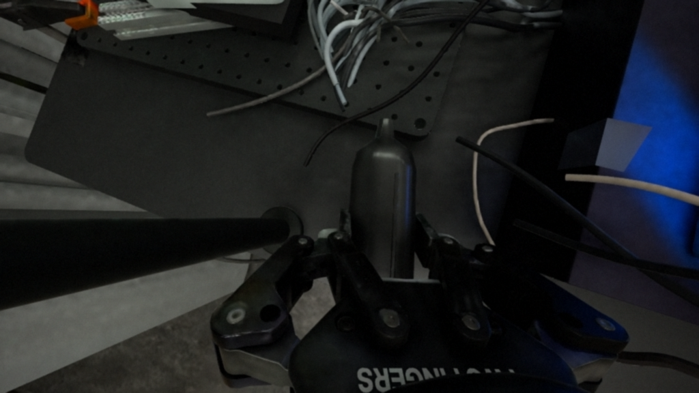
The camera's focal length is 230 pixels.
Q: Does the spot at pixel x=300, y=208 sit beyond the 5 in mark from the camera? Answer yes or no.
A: yes
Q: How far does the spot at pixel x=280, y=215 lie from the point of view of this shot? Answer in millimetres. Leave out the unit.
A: 241
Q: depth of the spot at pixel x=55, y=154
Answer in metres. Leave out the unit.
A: 0.304
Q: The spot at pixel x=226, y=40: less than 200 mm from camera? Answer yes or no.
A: no
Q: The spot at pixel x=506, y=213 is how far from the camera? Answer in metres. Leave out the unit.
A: 0.211
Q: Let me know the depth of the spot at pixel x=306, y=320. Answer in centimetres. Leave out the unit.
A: 102.9
